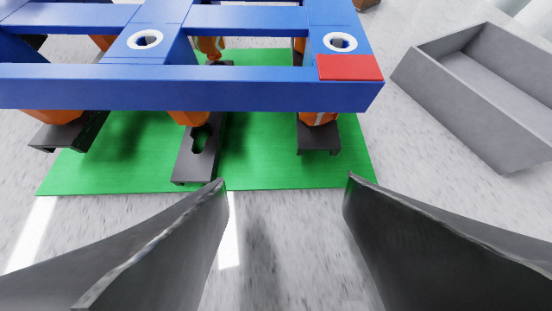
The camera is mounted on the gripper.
**Question:** How far to go forward till I'm level with the black bar at (308, 139)?
A) 3.0 cm
B) 1.8 cm
C) 1.1 cm
**Answer:** A

**Question:** Is the gripper to the left of the black bar at (308, 139) in the image?
A) No
B) Yes
**Answer:** B

**Question:** Lateral offset, tool tip to the surface at (410, 101)?
A) 12.8 cm to the left
B) 12.8 cm to the right
**Answer:** B

